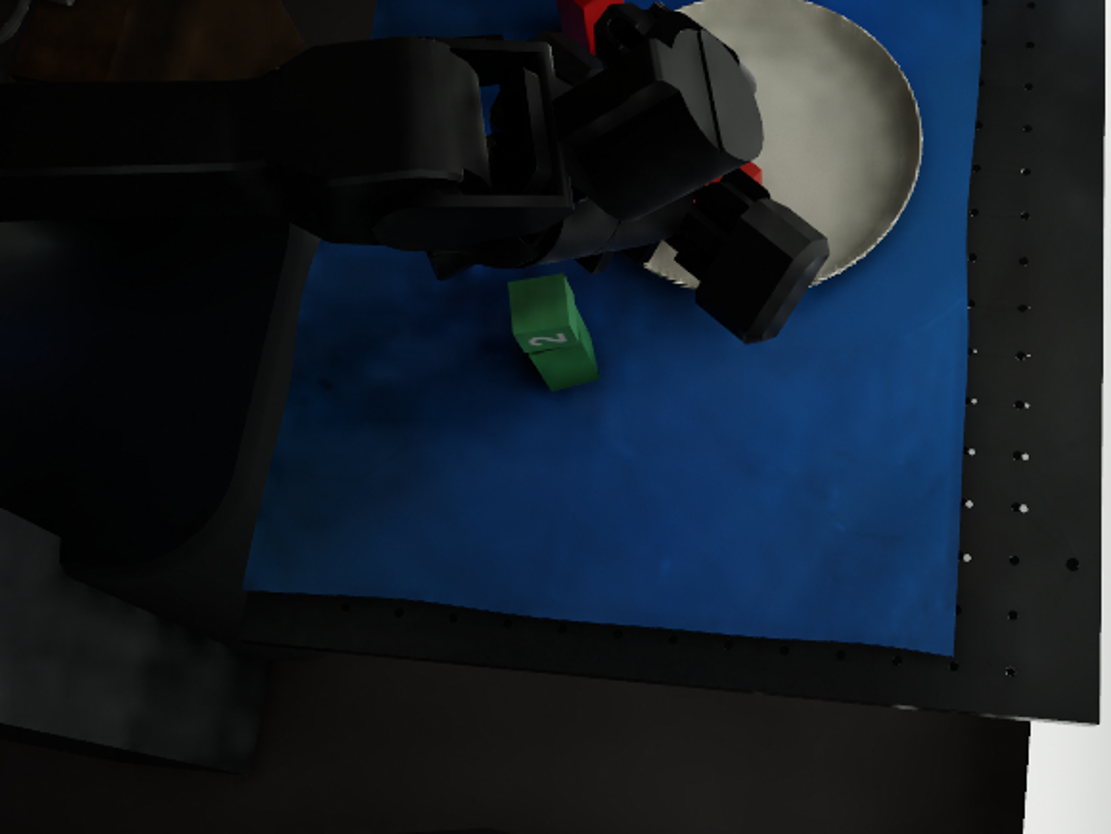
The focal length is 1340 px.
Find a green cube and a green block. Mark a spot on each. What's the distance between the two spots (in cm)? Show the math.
Green cube: pixel (535, 300), depth ≈ 67.4 cm
Green block: pixel (567, 367), depth ≈ 72.1 cm
Gap across the image ≈ 3.4 cm
Depth gap = 72.1 - 67.4 = 4.7 cm
Straight-line distance = √(gap across the image² + depth gap²) = √(3.4² + 4.7²) = 5.8 cm
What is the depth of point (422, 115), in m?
0.50
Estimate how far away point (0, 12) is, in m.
1.19
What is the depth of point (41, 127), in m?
0.47
